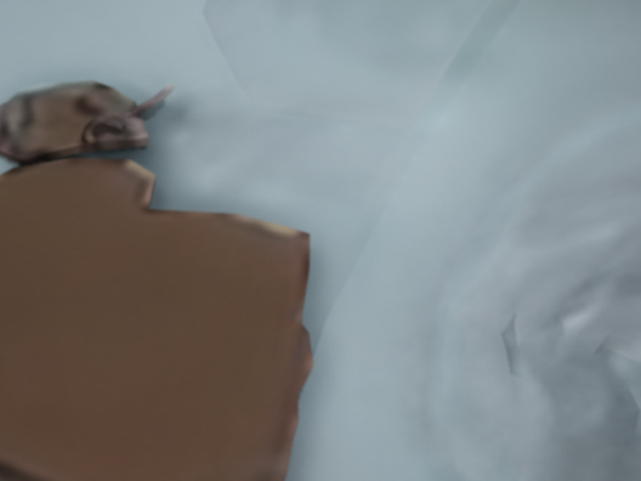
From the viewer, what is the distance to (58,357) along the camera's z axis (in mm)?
487

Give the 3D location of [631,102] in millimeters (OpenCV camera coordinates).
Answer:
(97, -43, 555)

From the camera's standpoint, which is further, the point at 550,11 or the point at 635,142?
the point at 550,11

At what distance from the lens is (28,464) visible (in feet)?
1.533

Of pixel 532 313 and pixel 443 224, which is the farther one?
pixel 443 224

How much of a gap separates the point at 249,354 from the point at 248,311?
0.015 m

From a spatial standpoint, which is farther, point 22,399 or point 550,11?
point 550,11

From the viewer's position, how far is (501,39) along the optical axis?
0.571 m

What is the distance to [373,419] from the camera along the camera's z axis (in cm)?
48.7

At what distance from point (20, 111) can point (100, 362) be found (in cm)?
9.3

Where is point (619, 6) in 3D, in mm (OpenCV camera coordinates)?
(98, -76, 583)

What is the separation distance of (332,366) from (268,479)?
0.154 ft

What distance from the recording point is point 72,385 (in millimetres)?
482

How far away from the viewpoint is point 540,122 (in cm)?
55.1

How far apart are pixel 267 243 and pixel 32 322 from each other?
0.233ft

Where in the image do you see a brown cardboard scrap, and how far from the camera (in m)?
(152, 382), 0.485 m

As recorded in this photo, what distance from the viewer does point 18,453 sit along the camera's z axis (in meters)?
0.469

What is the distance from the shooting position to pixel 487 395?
0.472m
